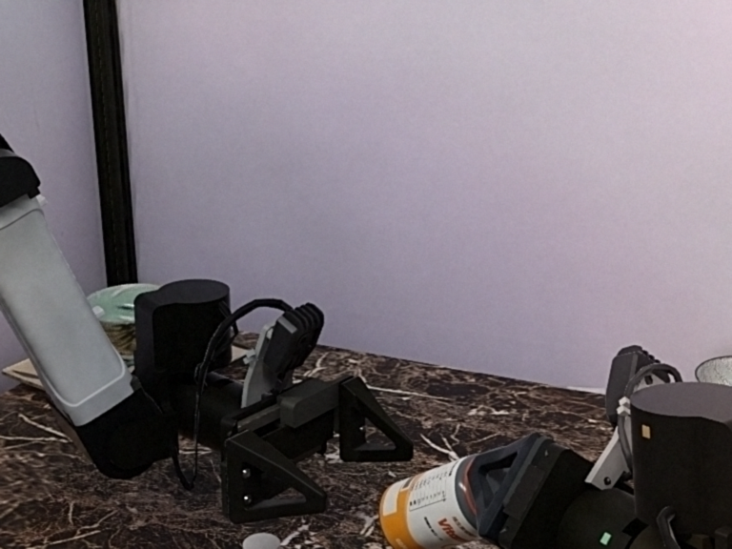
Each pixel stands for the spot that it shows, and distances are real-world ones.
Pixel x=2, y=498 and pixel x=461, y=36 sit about 0.66 metres from each other.
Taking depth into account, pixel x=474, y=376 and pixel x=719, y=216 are 0.32 metres apart.
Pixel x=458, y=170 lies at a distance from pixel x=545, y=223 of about 0.11 metres.
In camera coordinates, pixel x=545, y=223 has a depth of 1.24 metres.
